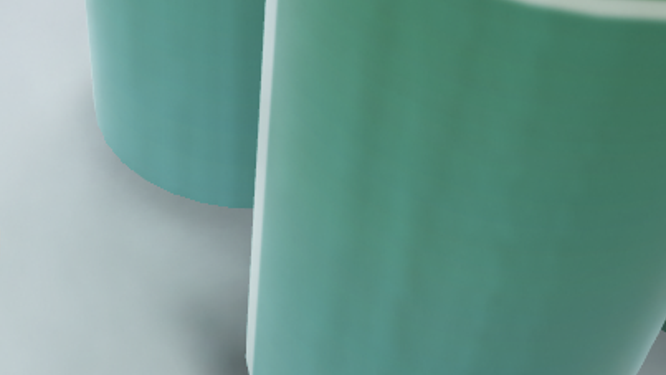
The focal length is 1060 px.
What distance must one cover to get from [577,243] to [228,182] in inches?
3.41

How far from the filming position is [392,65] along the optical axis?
3.85 inches

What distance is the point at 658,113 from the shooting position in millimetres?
96

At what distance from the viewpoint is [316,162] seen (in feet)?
0.37

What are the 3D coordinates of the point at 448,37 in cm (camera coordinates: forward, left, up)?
(9.3, -1.0, 1.3)

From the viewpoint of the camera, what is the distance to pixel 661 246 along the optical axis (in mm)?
112

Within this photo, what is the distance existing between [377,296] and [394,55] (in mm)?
33

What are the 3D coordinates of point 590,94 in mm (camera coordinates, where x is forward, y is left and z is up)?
(93, -22, 8)

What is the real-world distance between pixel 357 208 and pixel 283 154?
0.01m

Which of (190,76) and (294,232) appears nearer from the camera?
(294,232)

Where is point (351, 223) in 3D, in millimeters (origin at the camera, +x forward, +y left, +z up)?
(114, -2, -4)

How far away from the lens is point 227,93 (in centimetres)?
16.8

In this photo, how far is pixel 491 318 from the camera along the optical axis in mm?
115

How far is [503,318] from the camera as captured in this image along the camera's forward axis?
0.12 m

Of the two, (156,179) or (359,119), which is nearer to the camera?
(359,119)

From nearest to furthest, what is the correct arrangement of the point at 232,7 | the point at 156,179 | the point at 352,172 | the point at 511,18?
the point at 511,18, the point at 352,172, the point at 232,7, the point at 156,179

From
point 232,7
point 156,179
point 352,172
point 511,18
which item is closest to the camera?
point 511,18

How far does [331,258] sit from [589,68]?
0.04 metres

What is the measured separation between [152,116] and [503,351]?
82mm

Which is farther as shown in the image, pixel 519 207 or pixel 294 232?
pixel 294 232

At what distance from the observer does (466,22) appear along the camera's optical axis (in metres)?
0.09

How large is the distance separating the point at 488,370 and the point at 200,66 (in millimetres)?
70

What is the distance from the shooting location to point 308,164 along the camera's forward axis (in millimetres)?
116
